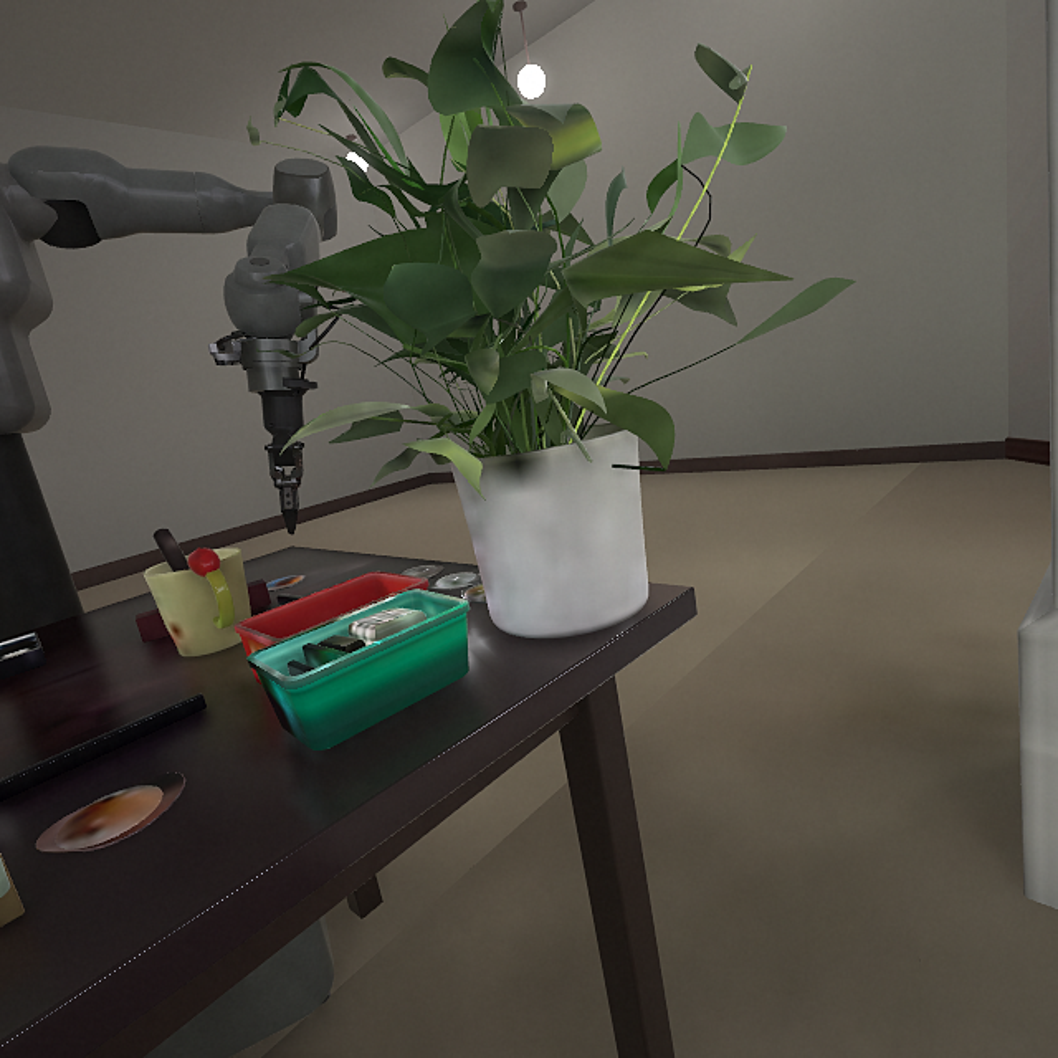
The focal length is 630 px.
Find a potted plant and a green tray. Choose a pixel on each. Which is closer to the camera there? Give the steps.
Potted plant: at (551, 485), depth ≈ 49.4 cm
Green tray: at (356, 700), depth ≈ 43.3 cm
Compare the depths: 43.3 < 49.4
Closer to the camera: green tray
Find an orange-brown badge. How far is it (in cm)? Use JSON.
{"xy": [124, 807], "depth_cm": 39.0}
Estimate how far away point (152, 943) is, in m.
0.286
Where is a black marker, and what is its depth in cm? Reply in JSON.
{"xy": [113, 738], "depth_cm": 47.8}
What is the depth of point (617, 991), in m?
0.712
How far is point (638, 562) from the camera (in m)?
0.553
